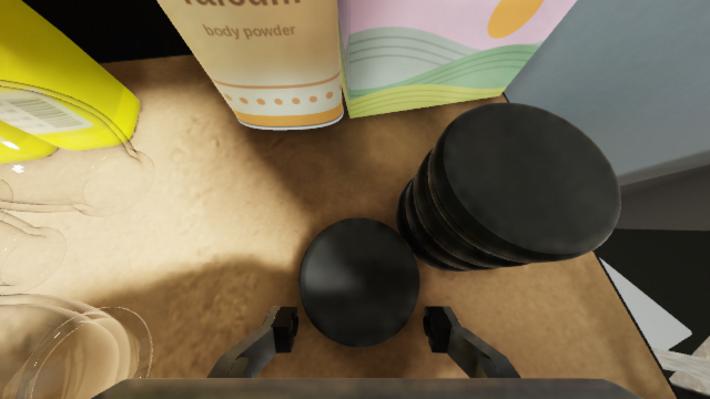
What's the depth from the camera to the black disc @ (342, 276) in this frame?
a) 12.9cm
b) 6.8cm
a
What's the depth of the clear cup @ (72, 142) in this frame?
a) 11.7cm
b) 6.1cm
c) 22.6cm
a
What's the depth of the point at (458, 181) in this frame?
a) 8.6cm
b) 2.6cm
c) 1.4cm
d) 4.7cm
a
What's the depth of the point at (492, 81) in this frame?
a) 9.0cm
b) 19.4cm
b
